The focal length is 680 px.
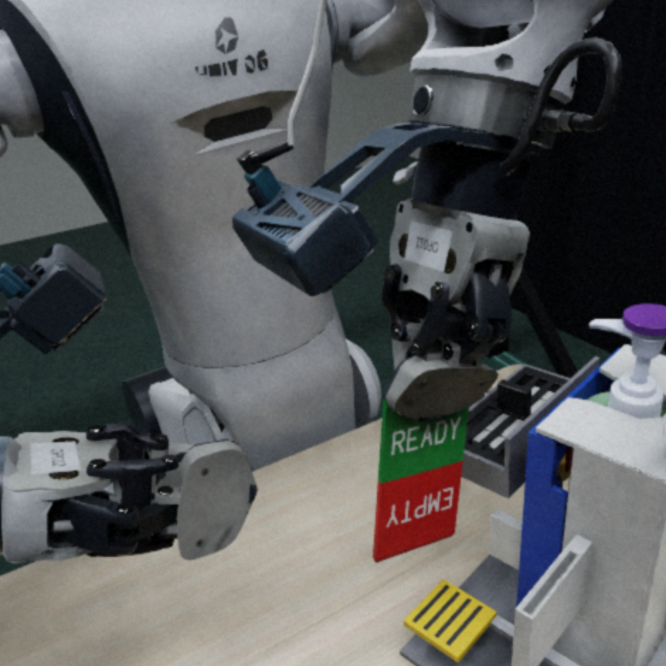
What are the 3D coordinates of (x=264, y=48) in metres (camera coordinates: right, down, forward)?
(-0.061, -0.258, 0.629)

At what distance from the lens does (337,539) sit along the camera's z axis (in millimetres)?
674

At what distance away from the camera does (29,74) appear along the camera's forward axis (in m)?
0.621

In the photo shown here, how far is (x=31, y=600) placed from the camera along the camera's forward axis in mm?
647

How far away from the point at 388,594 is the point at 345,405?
29.3 centimetres

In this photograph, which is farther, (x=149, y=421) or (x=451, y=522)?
(x=149, y=421)

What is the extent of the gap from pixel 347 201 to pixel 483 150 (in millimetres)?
80

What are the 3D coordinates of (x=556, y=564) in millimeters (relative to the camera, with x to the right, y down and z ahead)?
(147, 152, 433)

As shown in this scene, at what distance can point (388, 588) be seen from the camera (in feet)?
2.013

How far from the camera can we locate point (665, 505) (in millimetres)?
393

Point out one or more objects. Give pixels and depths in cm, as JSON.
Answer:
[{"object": "dark grey slotted tray", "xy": [517, 404], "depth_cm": 53.4}, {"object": "white box-shaped stand", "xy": [636, 505], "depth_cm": 40.8}, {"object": "sign", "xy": [408, 471], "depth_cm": 39.1}]

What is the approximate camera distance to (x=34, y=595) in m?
0.651

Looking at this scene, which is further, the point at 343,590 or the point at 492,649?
the point at 343,590

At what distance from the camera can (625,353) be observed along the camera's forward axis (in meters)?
0.514

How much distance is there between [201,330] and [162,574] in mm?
261

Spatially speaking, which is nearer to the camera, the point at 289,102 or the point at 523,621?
the point at 523,621

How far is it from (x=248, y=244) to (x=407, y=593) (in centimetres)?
41.8

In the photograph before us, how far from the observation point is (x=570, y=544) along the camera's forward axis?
0.446 meters
